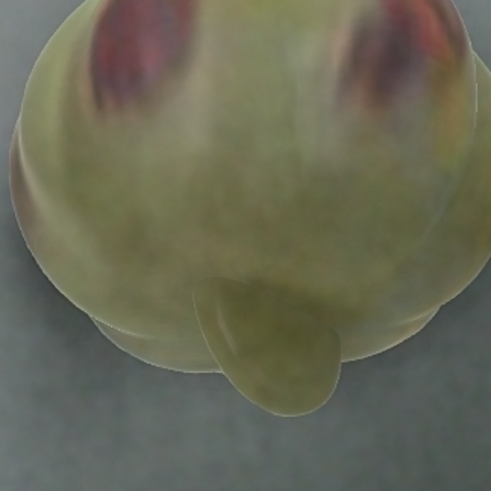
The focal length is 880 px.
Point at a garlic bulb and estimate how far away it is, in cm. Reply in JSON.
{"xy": [275, 240], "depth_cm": 9.0}
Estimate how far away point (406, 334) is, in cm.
10.8
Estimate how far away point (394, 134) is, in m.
0.085
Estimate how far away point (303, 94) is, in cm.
8.6
